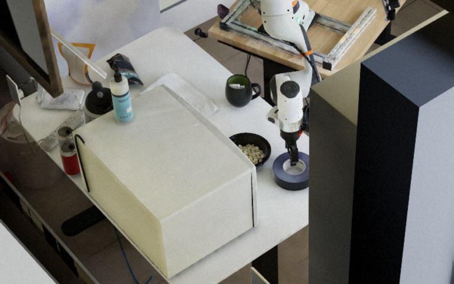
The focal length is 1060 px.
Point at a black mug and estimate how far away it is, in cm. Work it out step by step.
Pixel: (237, 101)
Edges: (231, 105), (248, 79)
Span in the image = √((248 − 231)² + (105 − 79)²) = 31 px
Real span ≈ 12.2 cm
Depth = focal length × real span / span in the image = 1060 × 12.2 / 31 = 417.2 cm
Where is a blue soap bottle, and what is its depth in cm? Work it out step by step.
Pixel: (122, 91)
Edges: (112, 101), (130, 98)
Span in the image = √((130 − 112)² + (101 − 98)²) = 18 px
Real span ≈ 6.1 cm
Depth = focal length × real span / span in the image = 1060 × 6.1 / 18 = 359.2 cm
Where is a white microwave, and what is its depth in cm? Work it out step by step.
Pixel: (191, 205)
Edges: (109, 111), (229, 241)
Span in the image = √((229 − 109)² + (241 − 111)²) = 177 px
Real span ≈ 60.6 cm
Depth = focal length × real span / span in the image = 1060 × 60.6 / 177 = 362.9 cm
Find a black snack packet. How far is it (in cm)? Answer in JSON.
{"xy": [120, 60], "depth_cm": 424.2}
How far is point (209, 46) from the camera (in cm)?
551.9
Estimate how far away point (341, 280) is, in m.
2.440
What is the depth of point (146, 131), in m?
3.604
